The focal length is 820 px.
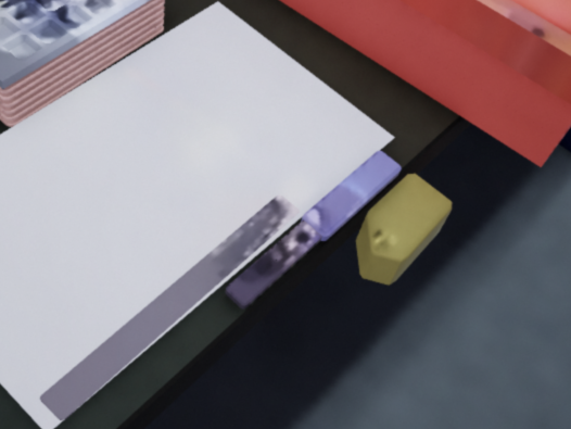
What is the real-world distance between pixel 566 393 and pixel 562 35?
3.197 ft

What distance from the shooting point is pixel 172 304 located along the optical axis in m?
0.405

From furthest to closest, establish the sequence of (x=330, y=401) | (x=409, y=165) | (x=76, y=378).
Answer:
(x=330, y=401) → (x=409, y=165) → (x=76, y=378)

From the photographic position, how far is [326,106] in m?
0.493

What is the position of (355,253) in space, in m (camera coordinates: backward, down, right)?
(-1.372, 0.065, 0.118)

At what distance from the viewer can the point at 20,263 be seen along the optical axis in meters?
0.405

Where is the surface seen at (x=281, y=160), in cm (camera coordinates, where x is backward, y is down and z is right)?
(-46.5, -3.1, -0.2)

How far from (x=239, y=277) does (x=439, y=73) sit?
0.186 metres

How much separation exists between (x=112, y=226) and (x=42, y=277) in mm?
44

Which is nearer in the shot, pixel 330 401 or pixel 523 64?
pixel 523 64

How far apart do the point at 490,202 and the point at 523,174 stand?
0.345ft

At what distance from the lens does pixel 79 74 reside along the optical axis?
470mm

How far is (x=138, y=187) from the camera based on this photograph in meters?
0.440

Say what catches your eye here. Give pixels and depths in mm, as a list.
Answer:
- white sheet (48, 244): 413 mm

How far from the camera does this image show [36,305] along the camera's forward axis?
394 millimetres

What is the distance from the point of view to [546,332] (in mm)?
1342

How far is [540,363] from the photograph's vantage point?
130.9cm

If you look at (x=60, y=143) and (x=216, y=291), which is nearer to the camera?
(x=216, y=291)
